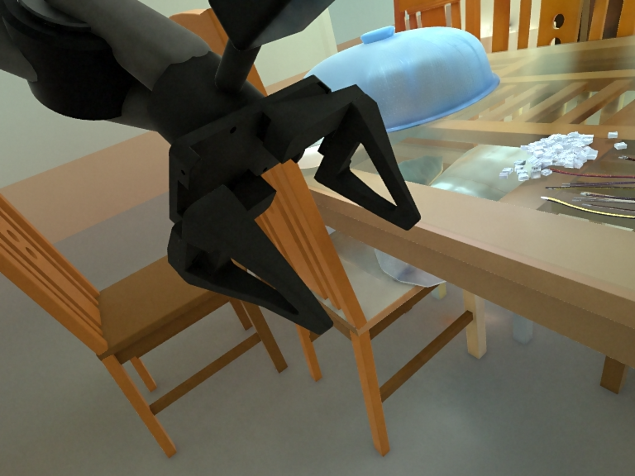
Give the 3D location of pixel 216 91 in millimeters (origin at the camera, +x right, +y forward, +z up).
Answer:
(-50, 175, 73)

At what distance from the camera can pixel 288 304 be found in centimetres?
16.8

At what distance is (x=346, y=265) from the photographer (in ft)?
2.999

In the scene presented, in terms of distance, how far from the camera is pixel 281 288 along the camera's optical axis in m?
0.152

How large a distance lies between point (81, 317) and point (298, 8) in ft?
3.389

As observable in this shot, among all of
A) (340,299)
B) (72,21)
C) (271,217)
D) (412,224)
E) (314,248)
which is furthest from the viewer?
(271,217)

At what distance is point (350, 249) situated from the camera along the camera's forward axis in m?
0.972

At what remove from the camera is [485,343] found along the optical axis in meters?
1.083

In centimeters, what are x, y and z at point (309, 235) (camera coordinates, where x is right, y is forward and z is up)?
(-1.4, 60.5, 0.4)

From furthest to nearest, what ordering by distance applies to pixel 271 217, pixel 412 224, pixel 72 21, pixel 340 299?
pixel 271 217
pixel 340 299
pixel 412 224
pixel 72 21

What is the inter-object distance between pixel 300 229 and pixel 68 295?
0.700 meters

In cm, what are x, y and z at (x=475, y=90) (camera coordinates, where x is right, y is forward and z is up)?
(33.2, 74.2, 31.1)

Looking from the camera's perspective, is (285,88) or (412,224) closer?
(285,88)

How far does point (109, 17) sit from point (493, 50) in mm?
1296

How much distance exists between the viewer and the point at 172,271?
1152 mm

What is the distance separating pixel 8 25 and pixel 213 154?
107mm

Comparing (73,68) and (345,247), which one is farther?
(345,247)

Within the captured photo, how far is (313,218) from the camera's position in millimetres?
577

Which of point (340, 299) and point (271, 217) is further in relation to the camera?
point (271, 217)

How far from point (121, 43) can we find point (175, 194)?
78 mm

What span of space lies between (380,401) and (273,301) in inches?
30.98

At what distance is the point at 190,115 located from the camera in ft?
0.573

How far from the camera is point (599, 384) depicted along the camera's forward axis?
3.060 feet
